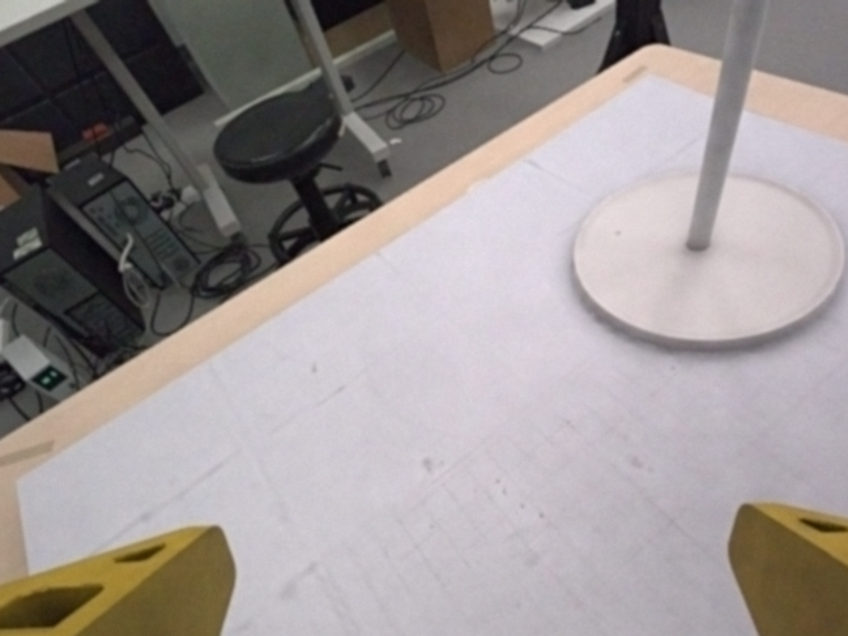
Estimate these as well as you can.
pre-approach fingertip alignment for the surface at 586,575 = 7 cm to the right; 19 cm down
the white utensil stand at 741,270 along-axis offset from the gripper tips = 33 cm
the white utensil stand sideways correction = 22 cm to the right
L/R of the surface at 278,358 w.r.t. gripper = Left
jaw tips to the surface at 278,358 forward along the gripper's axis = 37 cm
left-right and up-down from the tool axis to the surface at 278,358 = 17 cm to the left; 15 cm down
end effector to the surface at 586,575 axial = 15 cm
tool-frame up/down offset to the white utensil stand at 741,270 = 5 cm down
